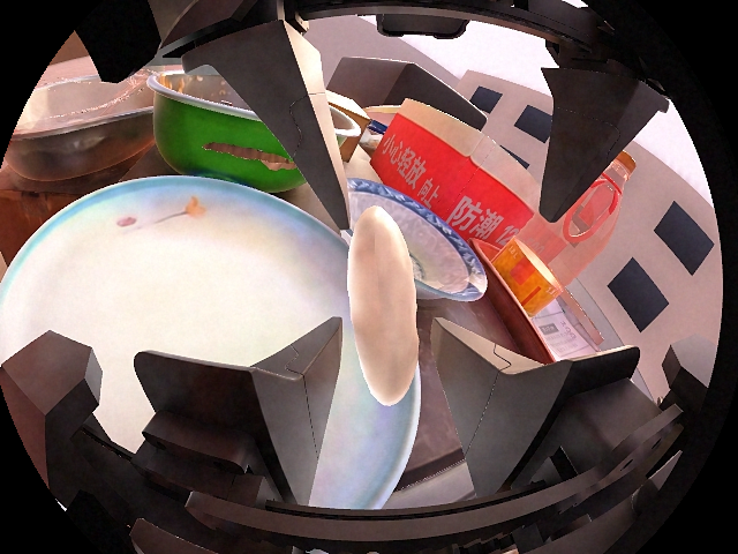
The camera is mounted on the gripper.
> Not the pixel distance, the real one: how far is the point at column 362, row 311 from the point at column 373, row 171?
19.3 inches
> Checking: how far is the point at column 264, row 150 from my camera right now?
7.6 inches
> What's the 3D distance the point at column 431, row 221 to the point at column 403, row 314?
9.7 inches
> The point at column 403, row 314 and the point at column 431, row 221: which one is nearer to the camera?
The point at column 403, row 314
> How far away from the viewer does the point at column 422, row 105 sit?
15.8 inches
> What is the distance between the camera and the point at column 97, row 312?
3.6 inches
